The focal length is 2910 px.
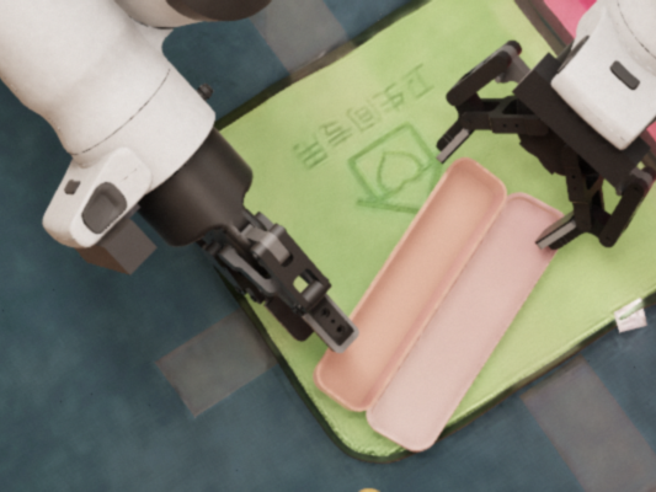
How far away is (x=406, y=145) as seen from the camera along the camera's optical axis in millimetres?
2075

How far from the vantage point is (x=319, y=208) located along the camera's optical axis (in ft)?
6.769

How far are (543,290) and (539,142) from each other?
4.43 inches

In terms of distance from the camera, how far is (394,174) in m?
2.066

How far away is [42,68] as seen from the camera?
1.829m

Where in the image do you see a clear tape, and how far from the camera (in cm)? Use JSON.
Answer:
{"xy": [555, 400], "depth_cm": 197.5}

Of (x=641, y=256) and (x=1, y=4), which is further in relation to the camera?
(x=641, y=256)

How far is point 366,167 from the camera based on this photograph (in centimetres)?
207.2

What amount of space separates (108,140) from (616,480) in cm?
41.0

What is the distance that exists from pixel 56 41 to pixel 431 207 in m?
0.333

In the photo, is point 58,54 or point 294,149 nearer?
point 58,54

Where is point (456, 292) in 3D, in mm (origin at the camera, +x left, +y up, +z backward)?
(-88, -32, -2009)

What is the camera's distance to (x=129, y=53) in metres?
1.852

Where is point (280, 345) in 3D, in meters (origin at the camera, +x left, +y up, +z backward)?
(0.033, -0.069, -2.021)

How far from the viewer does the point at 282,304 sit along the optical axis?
77.78 inches

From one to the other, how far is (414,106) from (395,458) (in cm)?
27.2

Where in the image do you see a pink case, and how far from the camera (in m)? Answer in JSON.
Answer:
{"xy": [425, 309], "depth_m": 2.010}

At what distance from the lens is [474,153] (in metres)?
2.064
